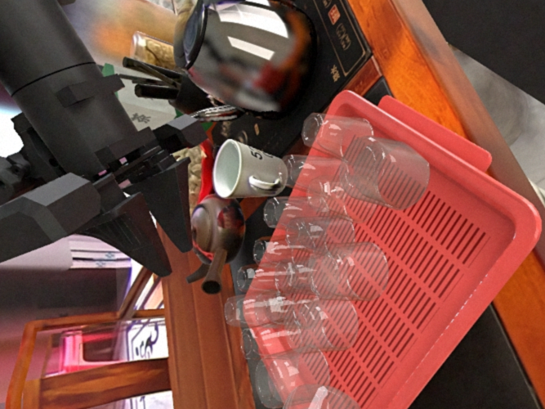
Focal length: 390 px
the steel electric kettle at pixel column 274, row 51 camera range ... 471 millimetres.
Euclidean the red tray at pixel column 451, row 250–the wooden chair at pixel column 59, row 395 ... 1532 millimetres.
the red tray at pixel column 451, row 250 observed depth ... 283 millimetres.
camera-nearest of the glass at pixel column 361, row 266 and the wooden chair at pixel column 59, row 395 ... The glass.
